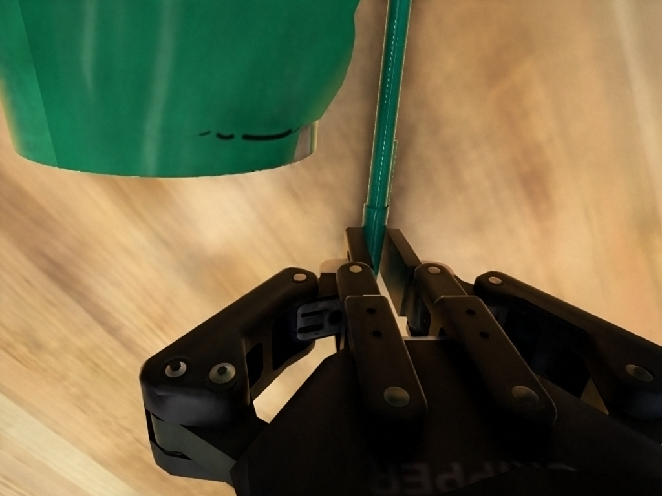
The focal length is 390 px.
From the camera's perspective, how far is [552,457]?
0.071 metres

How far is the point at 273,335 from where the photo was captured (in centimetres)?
12.3

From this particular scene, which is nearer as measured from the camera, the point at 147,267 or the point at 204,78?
the point at 204,78

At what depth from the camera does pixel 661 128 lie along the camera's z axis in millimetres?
166

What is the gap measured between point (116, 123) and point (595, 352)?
0.123 meters

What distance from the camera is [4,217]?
172mm

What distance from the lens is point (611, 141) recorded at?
0.167 m

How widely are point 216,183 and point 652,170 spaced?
192mm

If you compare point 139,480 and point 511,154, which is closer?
point 511,154

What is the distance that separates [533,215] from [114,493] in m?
0.306

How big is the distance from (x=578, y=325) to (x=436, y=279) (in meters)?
0.040

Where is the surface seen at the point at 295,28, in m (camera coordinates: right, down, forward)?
(-0.007, -0.044, 0.079)

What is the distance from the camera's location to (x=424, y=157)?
0.167 meters

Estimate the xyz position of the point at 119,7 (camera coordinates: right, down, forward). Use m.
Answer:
(-0.037, -0.042, 0.069)

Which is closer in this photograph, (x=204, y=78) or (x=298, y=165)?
(x=204, y=78)

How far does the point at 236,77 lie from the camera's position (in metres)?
0.079

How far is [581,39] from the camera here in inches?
5.88
